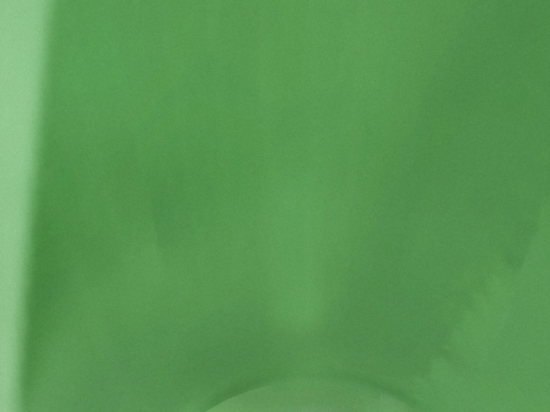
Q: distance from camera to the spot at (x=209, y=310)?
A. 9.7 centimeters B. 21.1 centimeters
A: A. 9.7 centimeters
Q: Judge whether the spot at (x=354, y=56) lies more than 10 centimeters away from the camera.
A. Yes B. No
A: B. No
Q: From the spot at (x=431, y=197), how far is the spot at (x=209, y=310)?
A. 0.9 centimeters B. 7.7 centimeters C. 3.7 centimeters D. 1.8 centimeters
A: C. 3.7 centimeters
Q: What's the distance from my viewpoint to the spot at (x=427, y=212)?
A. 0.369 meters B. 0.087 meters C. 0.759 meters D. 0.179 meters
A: B. 0.087 meters
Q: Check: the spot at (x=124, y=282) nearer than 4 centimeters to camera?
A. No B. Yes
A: A. No
